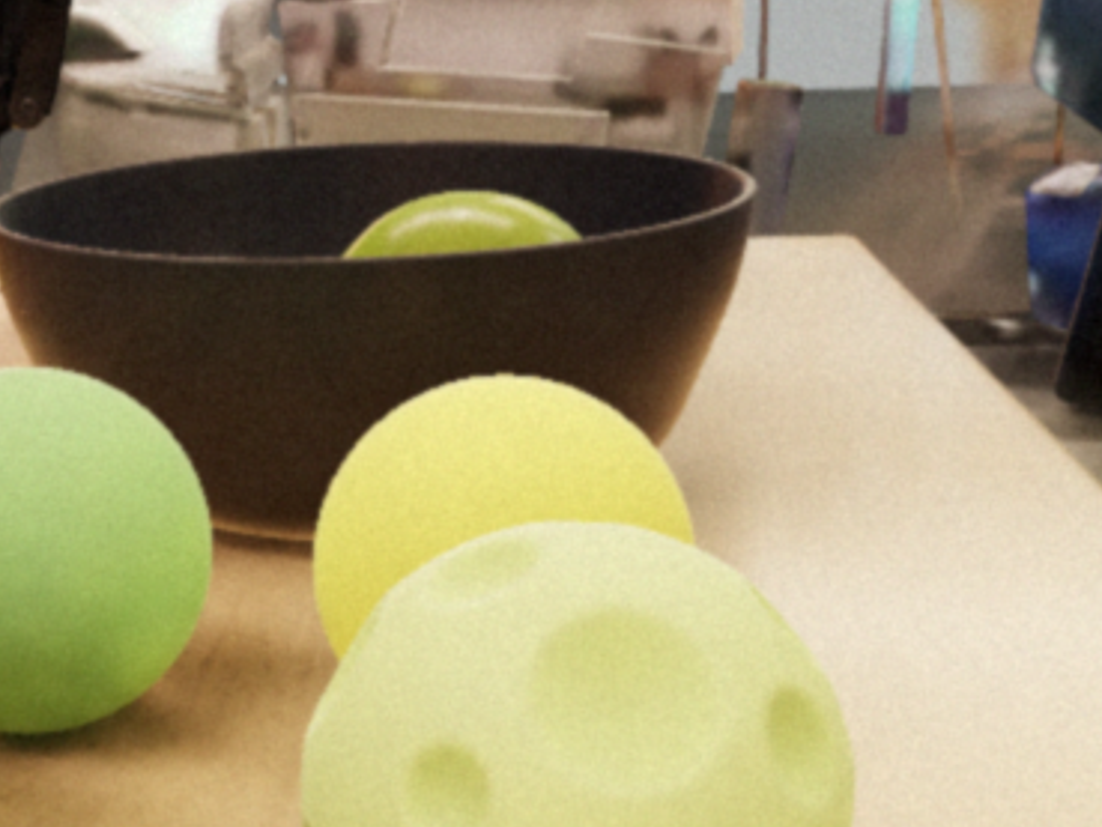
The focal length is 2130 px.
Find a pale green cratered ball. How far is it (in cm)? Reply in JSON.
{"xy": [682, 807], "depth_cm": 22.2}
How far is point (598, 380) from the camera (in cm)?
42.2
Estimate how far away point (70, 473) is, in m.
0.328
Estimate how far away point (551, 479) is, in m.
0.311
